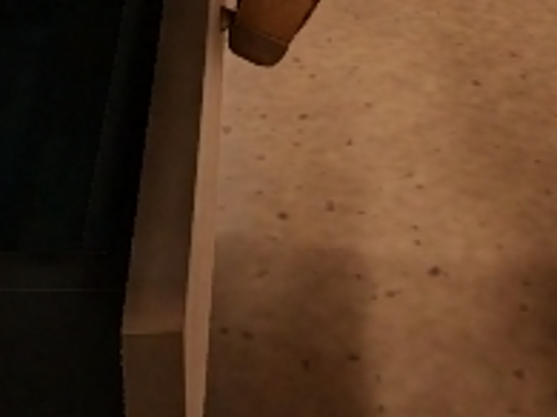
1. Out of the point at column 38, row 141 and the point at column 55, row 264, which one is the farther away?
the point at column 38, row 141
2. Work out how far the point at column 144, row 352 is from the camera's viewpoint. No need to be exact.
around 36 centimeters
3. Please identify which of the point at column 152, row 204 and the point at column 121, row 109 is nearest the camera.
the point at column 152, row 204
